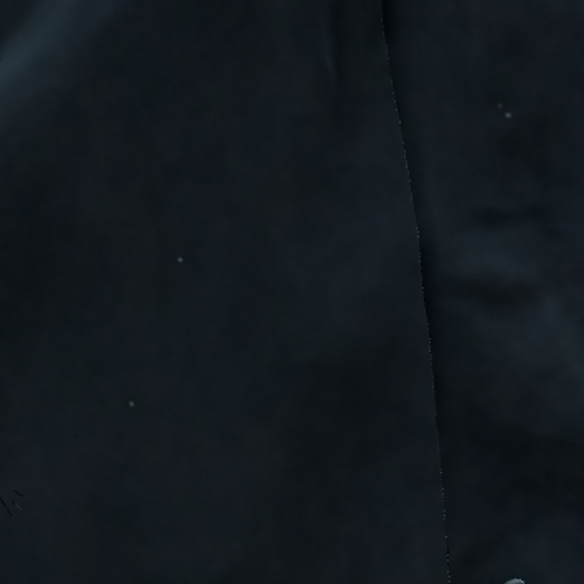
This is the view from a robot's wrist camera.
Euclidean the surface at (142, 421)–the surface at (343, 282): 6.1 cm.
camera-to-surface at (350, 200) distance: 14.9 cm.
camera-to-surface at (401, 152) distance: 15.4 cm.
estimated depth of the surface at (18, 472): 14.3 cm.
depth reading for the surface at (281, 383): 14.7 cm.
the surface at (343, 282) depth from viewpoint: 14.5 cm.
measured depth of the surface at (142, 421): 14.9 cm.
